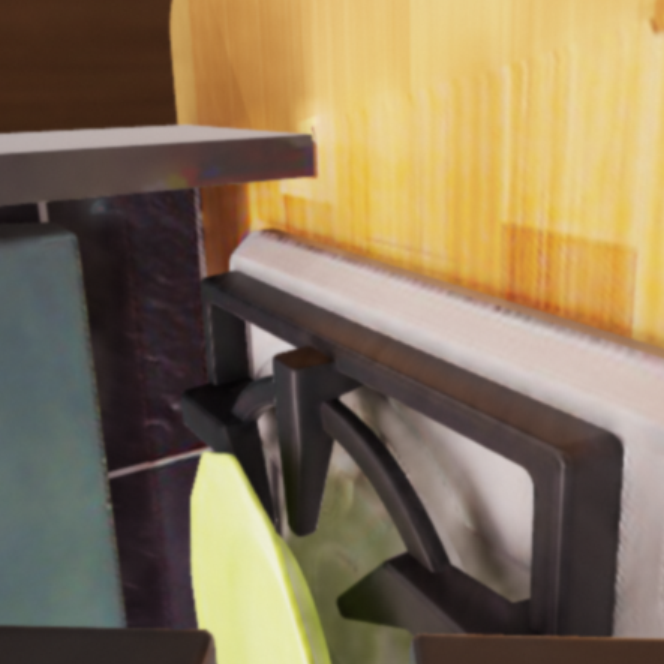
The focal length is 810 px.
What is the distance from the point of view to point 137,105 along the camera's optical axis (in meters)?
0.394

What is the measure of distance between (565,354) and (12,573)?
6.99 inches

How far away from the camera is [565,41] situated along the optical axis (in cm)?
12.4

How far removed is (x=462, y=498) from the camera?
0.490 feet

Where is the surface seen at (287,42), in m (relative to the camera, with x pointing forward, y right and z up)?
(0.201, -0.011, 0.071)

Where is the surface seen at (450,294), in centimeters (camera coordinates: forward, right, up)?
(15.2, 2.2, 0.7)

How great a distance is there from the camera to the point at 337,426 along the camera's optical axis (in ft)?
0.514

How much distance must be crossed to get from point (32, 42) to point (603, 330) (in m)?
0.321

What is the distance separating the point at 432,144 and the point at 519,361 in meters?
0.051

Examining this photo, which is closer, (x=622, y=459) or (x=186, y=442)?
(x=622, y=459)

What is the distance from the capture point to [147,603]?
0.974ft

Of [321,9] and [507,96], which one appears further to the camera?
[321,9]

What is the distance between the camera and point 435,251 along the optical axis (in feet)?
0.534

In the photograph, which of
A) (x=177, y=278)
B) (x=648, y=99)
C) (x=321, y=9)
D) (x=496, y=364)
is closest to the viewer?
(x=648, y=99)

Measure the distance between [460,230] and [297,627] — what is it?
0.077 meters

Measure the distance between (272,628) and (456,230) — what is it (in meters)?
0.094

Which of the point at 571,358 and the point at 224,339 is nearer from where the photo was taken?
the point at 571,358

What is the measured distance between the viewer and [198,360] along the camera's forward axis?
0.284 metres

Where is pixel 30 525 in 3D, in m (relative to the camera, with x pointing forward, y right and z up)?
(0.234, -0.084, -0.054)

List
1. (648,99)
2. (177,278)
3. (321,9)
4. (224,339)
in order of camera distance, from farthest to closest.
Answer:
(177,278) > (224,339) > (321,9) > (648,99)

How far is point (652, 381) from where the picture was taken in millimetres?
111

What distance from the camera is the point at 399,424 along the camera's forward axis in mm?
164

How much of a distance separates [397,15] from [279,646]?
5.18 inches
